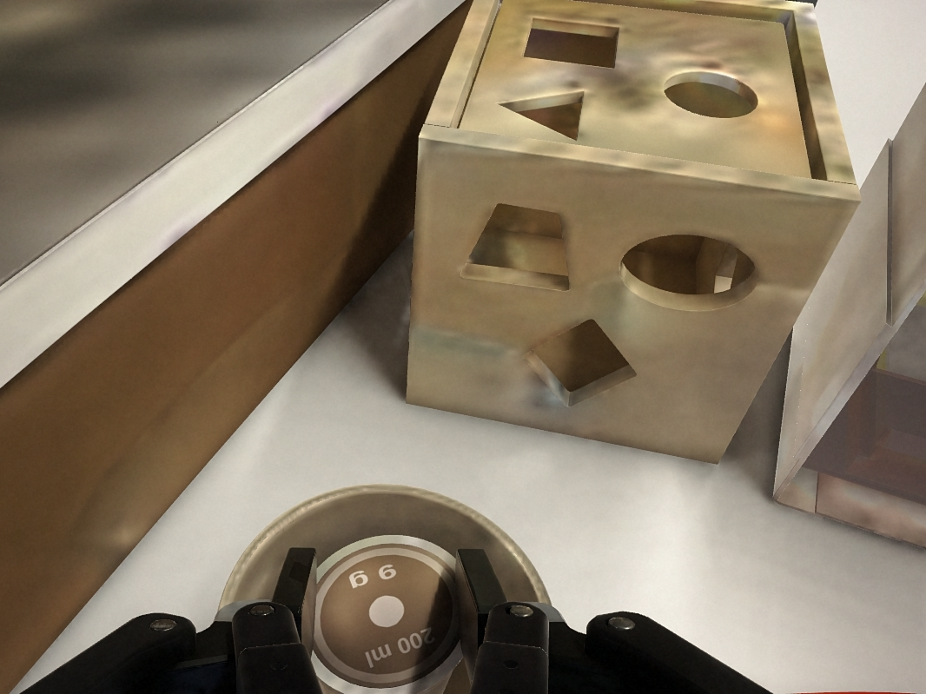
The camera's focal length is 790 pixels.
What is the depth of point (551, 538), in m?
0.323
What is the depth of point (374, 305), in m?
0.417
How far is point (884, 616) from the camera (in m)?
0.300
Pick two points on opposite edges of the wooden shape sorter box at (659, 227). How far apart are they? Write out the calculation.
True size: about 14.1 cm
Endpoints: (415, 215), (841, 236)
Size in pixels = sqrt((841 - 415)^2 + (236 - 215)^2) = 427 px
